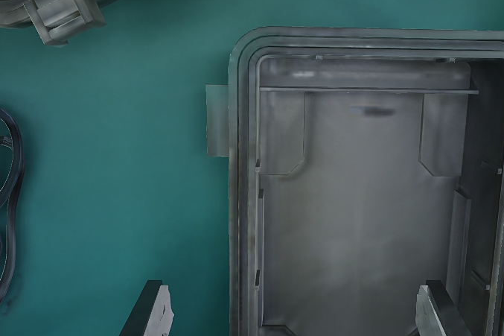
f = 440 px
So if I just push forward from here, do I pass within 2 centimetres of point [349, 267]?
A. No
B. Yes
A. No
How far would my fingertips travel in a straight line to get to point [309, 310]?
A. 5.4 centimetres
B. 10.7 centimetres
A. 5.4 centimetres
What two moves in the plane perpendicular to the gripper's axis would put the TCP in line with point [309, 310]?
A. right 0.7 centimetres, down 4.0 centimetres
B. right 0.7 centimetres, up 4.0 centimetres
A. right 0.7 centimetres, down 4.0 centimetres
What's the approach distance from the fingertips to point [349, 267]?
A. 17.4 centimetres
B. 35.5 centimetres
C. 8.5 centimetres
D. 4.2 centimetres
D. 4.2 centimetres
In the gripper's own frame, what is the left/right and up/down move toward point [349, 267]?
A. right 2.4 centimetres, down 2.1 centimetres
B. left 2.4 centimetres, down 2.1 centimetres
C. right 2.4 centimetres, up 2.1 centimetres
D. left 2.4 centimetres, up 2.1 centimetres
A. right 2.4 centimetres, down 2.1 centimetres
